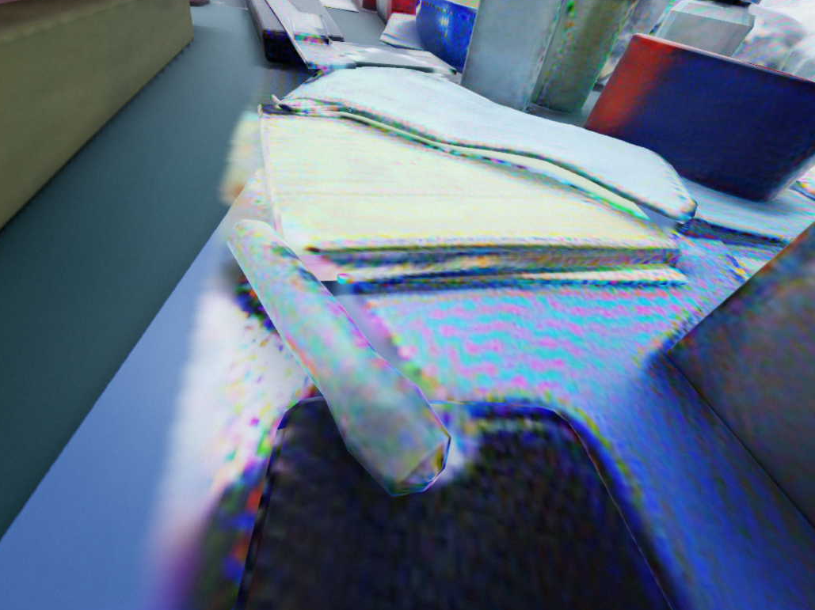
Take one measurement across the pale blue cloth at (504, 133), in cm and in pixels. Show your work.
Physical size ≈ 24.4 cm
Edges: (309, 78), (688, 186)
Apparent size = sqrt((688 - 309)^2 + (186 - 78)^2) = 394 px
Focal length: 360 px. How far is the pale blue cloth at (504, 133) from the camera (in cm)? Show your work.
Depth = focal length * physical size / apparent size = 360 * 24.4 / 394 = 22.3 cm
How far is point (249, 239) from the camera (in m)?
0.113
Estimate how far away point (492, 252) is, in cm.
13.9
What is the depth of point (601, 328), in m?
0.132
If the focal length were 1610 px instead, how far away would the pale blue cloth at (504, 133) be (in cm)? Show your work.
Depth = focal length * physical size / apparent size = 1610 * 24.4 / 394 = 99.7 cm
